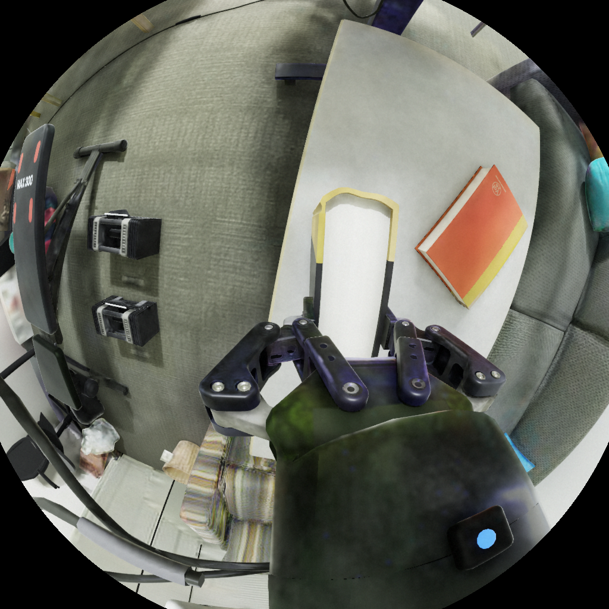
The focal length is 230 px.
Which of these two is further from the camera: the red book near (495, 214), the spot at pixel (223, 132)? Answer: My answer is the spot at pixel (223, 132).
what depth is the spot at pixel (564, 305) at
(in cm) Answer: 46.2 cm from the camera.
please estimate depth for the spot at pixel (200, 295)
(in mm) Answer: It's about 862 mm away.
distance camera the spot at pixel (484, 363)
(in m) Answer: Close to 0.087 m.
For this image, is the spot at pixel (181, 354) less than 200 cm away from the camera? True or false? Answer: True
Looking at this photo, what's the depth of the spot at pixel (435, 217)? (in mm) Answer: I'd estimate 346 mm.
